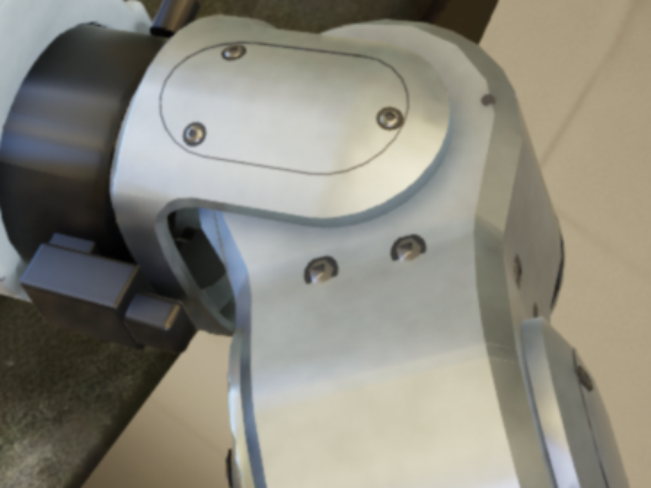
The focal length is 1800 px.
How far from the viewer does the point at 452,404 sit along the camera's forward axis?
0.851 feet

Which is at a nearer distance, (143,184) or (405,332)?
(405,332)

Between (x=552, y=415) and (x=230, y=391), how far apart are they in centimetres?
4.8

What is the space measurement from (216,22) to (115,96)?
0.022 m

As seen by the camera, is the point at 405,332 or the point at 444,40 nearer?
the point at 405,332

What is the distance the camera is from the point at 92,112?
0.319 metres

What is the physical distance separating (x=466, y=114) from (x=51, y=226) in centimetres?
8.1

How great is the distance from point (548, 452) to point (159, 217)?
0.254 feet

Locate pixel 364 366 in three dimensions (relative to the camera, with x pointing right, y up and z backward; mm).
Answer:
(6, -18, -266)

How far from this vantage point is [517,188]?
293 millimetres

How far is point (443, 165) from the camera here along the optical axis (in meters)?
0.291

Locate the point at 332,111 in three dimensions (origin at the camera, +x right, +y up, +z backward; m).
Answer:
(0.001, 0.021, -0.292)

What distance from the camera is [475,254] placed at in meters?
0.278

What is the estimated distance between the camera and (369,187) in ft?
0.941

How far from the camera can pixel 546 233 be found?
312mm

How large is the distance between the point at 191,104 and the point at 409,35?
39mm

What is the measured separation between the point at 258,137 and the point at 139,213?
2.6 centimetres

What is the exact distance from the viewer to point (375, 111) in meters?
0.291

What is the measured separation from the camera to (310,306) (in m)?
0.280

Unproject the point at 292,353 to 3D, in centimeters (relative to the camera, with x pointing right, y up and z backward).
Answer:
(-0.5, -1.6, -27.2)
